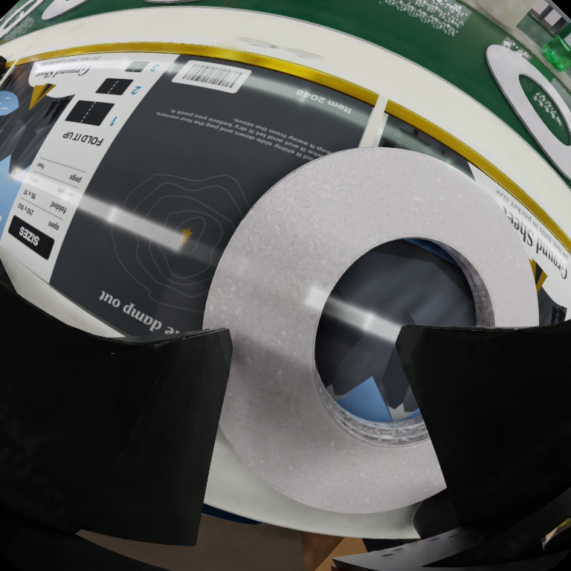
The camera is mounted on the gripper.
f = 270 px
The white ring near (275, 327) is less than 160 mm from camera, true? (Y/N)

Y

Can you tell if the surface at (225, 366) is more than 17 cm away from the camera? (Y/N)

N

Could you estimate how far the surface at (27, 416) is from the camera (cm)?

1.5 cm.

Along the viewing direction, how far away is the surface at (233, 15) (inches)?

Its depth is about 5.4 in.

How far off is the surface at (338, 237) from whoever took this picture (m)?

0.114 m.

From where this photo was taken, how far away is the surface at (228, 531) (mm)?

Roughly 790 mm from the viewpoint.

